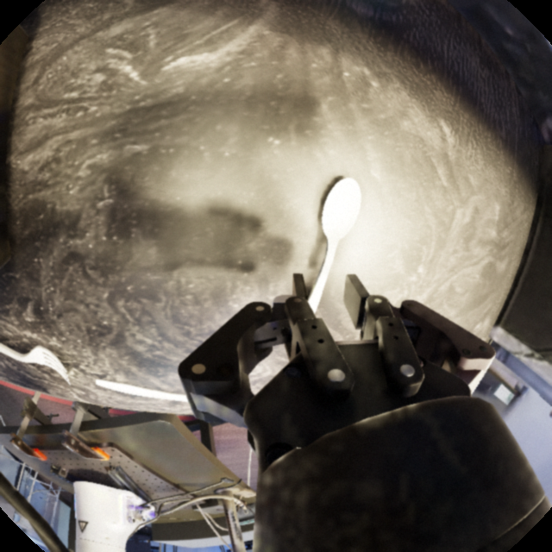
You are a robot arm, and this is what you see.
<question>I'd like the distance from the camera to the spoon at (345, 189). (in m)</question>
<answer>about 0.184 m</answer>
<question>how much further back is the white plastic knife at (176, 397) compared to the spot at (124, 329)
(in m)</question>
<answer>about 0.041 m</answer>
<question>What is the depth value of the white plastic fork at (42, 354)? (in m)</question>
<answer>about 0.161 m</answer>
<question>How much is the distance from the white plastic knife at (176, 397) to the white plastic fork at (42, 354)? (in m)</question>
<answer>about 0.152 m</answer>
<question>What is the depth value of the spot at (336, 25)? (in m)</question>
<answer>about 0.127 m</answer>
